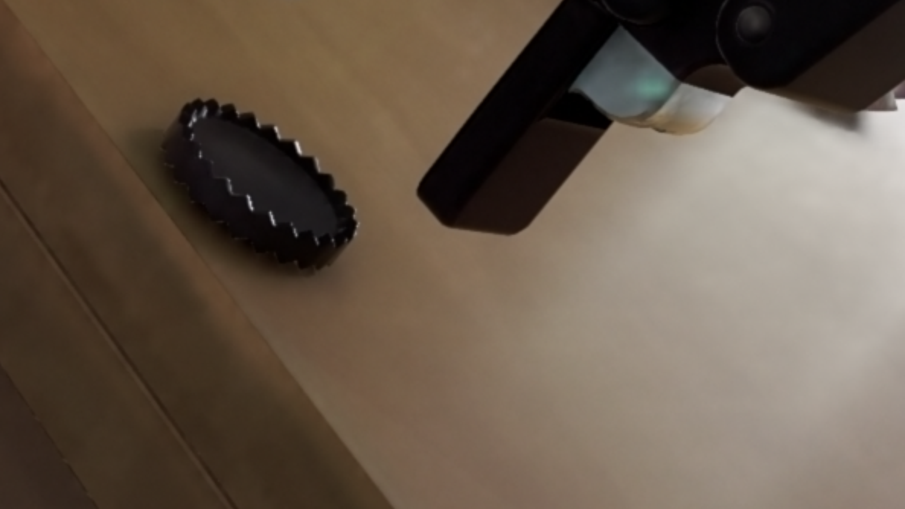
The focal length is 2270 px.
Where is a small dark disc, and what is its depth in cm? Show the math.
Location: (308, 232)
Opposite edges: (175, 118), (343, 251)
Apparent size = √((343 − 175)² + (251 − 118)²) = 214 px
Actual size ≈ 3.2 cm
Depth = focal length × actual size ÷ apparent size = 2270 × 3.2 ÷ 214 = 33.9 cm
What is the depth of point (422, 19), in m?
0.473
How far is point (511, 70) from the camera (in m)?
0.304
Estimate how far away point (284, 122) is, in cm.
37.8
